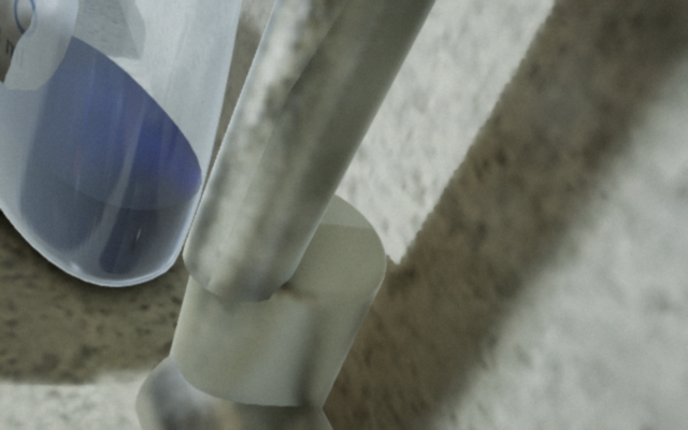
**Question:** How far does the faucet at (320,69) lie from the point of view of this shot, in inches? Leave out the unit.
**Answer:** 4.4

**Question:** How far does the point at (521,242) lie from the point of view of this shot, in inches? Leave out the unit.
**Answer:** 6.0

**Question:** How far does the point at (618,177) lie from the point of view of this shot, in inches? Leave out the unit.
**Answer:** 5.1

